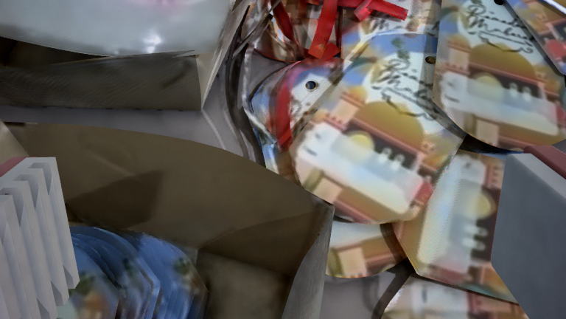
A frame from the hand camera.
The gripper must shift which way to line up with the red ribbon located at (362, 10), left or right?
Right.
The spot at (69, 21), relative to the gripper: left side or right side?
Left.
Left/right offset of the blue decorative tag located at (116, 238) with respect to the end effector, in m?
0.057 m left.
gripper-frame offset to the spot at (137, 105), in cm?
6.6 cm left; 2.7 cm down; 15.9 cm forward.
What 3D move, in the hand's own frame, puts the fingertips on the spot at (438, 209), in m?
0.060 m right; 0.053 m down; 0.105 m forward.
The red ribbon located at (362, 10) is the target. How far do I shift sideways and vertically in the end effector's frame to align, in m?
0.040 m right; 0.013 m up.
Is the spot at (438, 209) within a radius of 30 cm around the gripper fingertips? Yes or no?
Yes.
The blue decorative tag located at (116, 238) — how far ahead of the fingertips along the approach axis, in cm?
8.6 cm.
